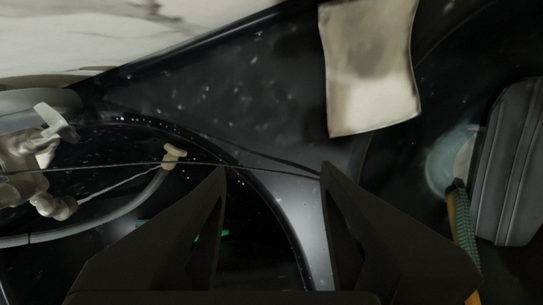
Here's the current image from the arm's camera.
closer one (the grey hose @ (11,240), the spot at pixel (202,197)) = The spot at pixel (202,197)
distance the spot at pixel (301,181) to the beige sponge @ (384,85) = 5 inches
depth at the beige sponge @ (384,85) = 9 inches
